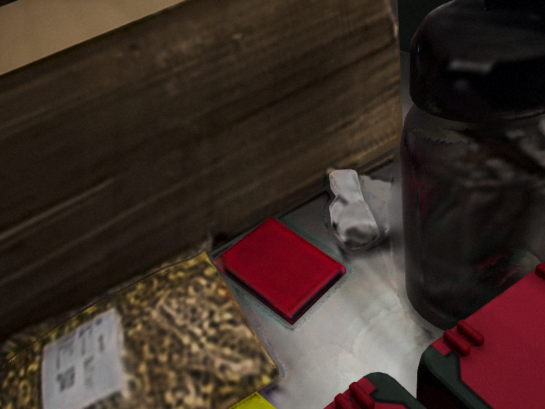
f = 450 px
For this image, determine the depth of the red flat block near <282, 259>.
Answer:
43 centimeters
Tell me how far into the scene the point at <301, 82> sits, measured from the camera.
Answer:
43 centimeters
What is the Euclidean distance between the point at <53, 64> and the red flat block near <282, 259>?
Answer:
26 centimeters
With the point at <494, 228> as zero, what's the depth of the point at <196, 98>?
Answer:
11 centimeters
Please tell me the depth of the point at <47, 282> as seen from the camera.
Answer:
39 centimeters
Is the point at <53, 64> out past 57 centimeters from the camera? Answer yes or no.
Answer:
no
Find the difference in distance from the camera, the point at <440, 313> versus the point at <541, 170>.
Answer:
9 centimeters
